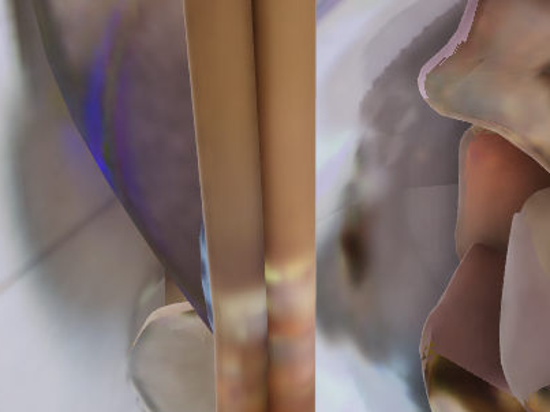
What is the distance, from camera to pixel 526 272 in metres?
0.11

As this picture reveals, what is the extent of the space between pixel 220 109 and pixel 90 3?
0.472 feet

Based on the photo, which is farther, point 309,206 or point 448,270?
point 448,270

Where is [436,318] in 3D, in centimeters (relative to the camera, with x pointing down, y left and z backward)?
(2.2, -3.1, -13.9)

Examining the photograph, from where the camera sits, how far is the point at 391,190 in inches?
6.27

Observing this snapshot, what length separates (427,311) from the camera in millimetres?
169

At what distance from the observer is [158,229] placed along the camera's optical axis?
0.21 metres

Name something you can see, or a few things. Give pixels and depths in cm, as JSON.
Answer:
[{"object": "wooden chopstick", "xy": [227, 133], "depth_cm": 5.7}]

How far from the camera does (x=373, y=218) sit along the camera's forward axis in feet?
0.52

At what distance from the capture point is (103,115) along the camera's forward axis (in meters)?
0.20

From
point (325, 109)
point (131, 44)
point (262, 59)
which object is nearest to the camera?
point (262, 59)

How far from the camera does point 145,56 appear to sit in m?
0.19

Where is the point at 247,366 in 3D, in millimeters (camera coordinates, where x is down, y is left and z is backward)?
(15, 3, -69)

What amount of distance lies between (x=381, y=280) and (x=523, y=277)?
52mm

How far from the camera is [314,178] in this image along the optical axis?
2.44 inches

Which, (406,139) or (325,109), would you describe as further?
(406,139)

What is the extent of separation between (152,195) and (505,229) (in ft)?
0.33
